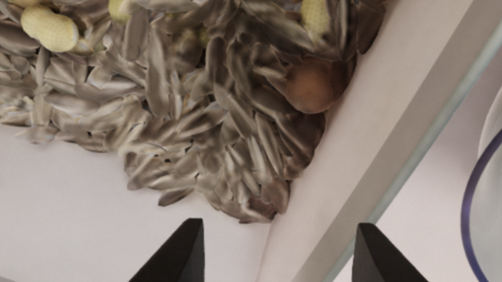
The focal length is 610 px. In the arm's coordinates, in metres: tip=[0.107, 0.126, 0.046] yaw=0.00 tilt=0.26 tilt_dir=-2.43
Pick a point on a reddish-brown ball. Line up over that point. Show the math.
Reddish-brown ball: at (318, 82)
Spot straight below the gripper: (339, 11)
Gap right in the picture ≈ -0.005 m
Gap up in the picture ≈ -0.029 m
Picture right, in the arm's axes = (cos(yaw), sin(yaw)) = (cos(0.00), sin(0.00)) = (1.000, 0.000)
Picture up, in the arm's axes = (-sin(yaw), cos(yaw)) = (0.000, 1.000)
Move = gap right × picture right + gap up × picture up = -0.005 × (1.000, 0.000) + (-0.029) × (0.000, 1.000) = (-0.005, -0.029) m
Goal = tip + move = (0.107, 0.126) + (-0.005, -0.029) = (0.102, 0.097) m
Distance to move = √((-0.005)² + (-0.029)²) = 0.029 m
Lined up to begin with (within 0.02 m)? 0.029 ≥ 0.02, so no
